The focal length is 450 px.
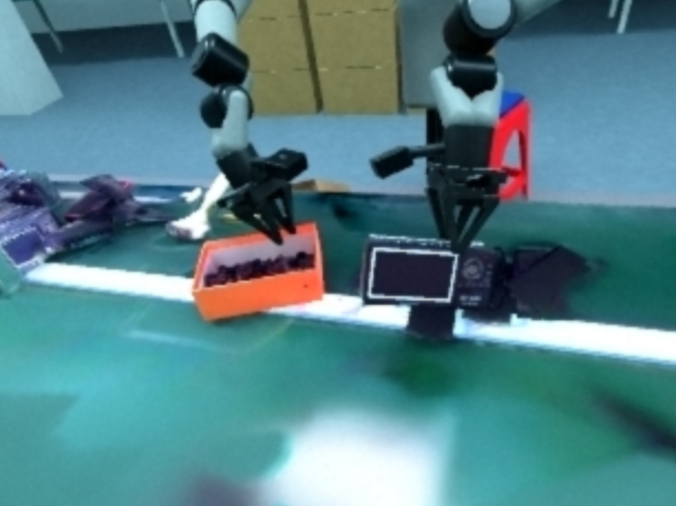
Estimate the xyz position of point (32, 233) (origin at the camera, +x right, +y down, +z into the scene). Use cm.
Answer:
(-56.0, -3.1, 83.6)

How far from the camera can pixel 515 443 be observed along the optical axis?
1.554 feet

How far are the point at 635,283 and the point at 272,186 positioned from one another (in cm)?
52.5

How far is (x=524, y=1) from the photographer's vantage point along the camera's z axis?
0.483 metres

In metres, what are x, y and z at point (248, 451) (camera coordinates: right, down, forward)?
(-0.102, 0.234, 0.511)

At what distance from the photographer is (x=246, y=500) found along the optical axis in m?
0.468

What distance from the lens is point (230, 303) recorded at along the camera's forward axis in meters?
0.662

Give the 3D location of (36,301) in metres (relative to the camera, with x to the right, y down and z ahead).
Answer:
(-0.521, 0.090, 0.783)

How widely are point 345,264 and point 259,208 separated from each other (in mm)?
191

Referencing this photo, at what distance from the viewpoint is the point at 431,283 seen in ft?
1.755

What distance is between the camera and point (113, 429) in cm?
56.0

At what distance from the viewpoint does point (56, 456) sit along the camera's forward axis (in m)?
0.543

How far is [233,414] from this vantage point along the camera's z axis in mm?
552

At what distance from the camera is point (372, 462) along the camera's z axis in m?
0.480

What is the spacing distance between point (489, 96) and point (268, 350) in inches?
16.89
